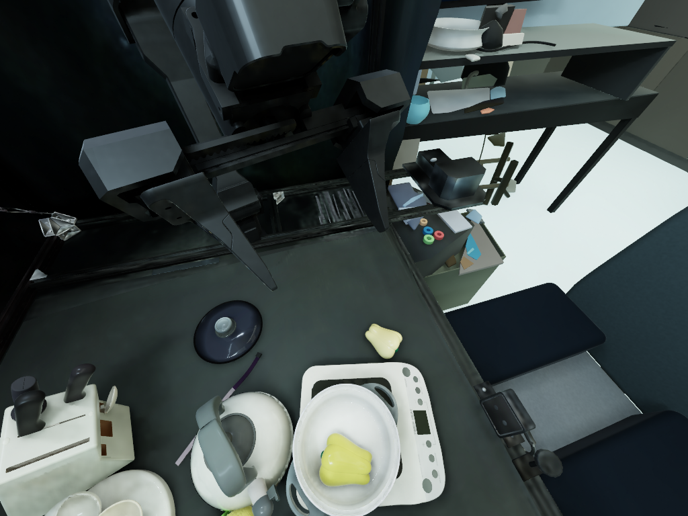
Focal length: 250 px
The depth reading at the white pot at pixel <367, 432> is 320 millimetres.
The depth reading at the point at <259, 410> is 315 millimetres.
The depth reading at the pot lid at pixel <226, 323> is 421 millimetres.
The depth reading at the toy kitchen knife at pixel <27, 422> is 233 millimetres.
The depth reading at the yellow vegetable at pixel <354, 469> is 282 millimetres.
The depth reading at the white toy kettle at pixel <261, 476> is 282 millimetres.
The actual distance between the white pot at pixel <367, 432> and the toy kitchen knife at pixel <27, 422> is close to 346 millimetres.
